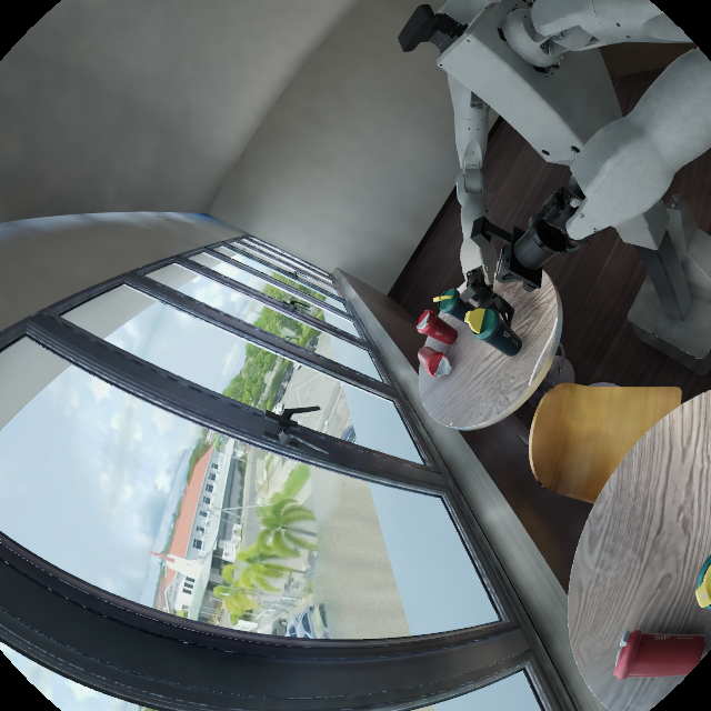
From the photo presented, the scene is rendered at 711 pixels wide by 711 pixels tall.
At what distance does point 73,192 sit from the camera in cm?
101.7

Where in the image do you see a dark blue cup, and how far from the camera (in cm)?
(496, 331), 71.4 cm

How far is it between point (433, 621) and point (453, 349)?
0.948m

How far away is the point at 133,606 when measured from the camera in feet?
0.764

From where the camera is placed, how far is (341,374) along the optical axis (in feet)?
4.114

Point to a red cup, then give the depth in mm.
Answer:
[438, 362], 1013 mm

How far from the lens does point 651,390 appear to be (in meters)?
0.611

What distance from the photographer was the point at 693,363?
0.820m

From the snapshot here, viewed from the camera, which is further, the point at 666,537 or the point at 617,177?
the point at 666,537

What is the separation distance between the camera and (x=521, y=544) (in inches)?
23.85

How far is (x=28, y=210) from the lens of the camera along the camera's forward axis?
0.748 meters

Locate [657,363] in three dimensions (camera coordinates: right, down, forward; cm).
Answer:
(154.3, 4.3, 110.7)

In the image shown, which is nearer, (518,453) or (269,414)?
(269,414)

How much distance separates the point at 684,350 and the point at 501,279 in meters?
1.171

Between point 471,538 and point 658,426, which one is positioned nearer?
point 658,426

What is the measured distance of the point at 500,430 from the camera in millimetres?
1330

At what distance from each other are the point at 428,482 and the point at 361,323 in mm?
1572

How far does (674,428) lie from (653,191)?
39.9cm

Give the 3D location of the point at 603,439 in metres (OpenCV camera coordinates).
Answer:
(0.713, 0.241, 0.697)
